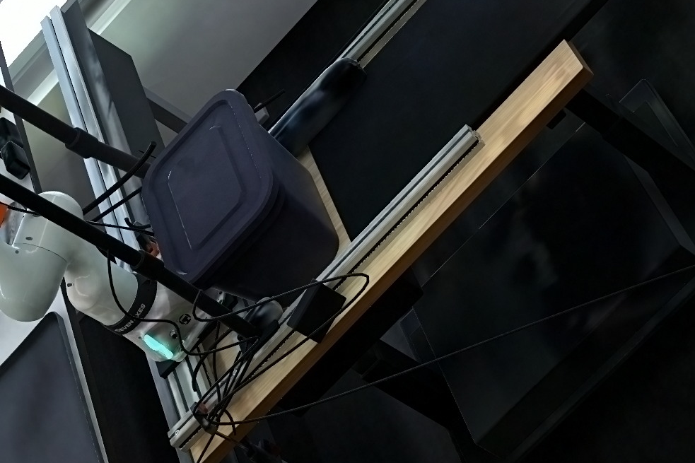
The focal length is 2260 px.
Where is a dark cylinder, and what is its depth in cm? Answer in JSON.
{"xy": [286, 133], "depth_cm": 440.8}
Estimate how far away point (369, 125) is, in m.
4.318
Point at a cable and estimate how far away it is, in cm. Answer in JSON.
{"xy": [109, 256], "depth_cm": 395.4}
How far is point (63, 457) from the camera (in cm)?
452.4
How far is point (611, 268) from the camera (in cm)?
446.5
